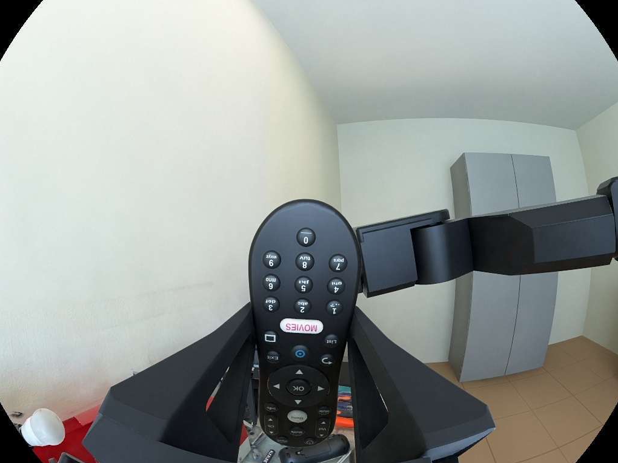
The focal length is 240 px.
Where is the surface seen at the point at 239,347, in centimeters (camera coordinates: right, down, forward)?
(-2.5, 4.1, 7.8)

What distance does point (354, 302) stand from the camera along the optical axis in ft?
0.31

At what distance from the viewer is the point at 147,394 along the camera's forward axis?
0.04 meters

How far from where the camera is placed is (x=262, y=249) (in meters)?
0.09

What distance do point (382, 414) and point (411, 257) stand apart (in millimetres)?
276

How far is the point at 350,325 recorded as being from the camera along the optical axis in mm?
97

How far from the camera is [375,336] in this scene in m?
0.07

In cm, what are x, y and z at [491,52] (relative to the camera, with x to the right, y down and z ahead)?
(119.1, -117.4, 95.9)

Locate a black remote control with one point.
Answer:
(287, 279)

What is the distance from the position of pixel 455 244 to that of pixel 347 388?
0.54m

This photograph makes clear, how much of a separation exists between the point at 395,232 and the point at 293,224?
0.863ft

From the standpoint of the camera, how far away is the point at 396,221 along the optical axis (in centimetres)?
32.6

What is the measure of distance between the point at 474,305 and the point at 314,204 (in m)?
1.95

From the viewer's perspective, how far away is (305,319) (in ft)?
0.31

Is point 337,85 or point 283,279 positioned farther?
point 337,85

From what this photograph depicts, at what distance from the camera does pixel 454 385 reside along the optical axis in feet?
0.14

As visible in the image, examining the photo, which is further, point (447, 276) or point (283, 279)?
point (447, 276)

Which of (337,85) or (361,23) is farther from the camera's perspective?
(337,85)
